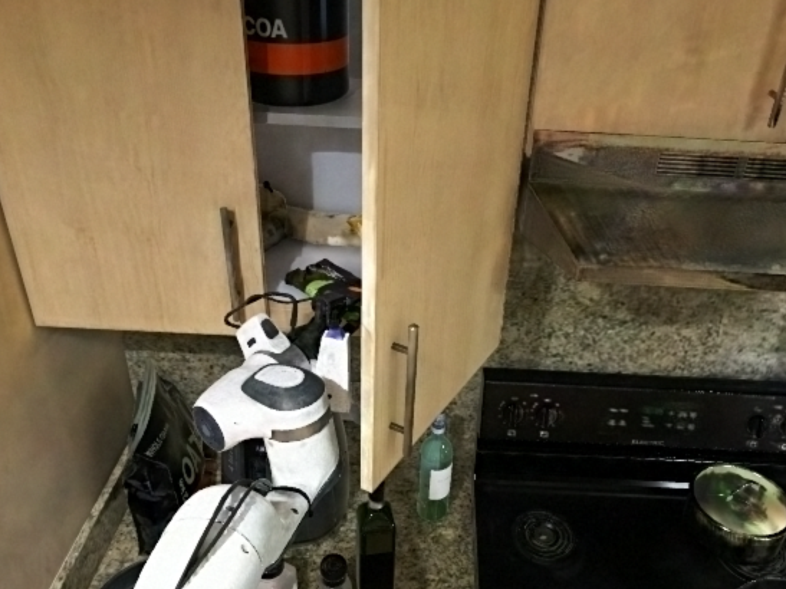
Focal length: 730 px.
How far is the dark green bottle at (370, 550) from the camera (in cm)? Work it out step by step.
Real size ≈ 7.9 cm
Endpoints: (354, 550), (394, 550)
Size in pixels = 394 - 354 = 40 px
Distance = focal length * real size / size in pixels = 730 * 7.9 / 40 = 144.2 cm
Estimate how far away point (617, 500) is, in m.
1.706
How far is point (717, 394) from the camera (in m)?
1.602
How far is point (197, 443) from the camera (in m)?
1.650
